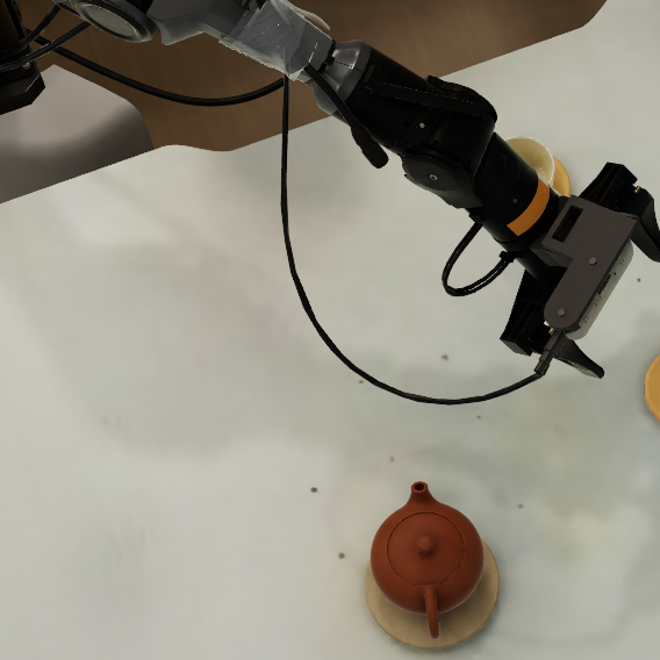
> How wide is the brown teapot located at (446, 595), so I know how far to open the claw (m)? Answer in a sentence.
The width across the brown teapot located at (446, 595) works out to 0.09 m.
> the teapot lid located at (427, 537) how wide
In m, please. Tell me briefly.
The teapot lid located at (427, 537) measures 0.06 m across.
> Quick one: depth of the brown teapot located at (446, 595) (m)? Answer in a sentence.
The range from the camera to the brown teapot located at (446, 595) is 2.14 m.
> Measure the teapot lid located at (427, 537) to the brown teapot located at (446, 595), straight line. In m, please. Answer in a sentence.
In the real scene, the teapot lid located at (427, 537) and the brown teapot located at (446, 595) are separated by 0.05 m, point to point.
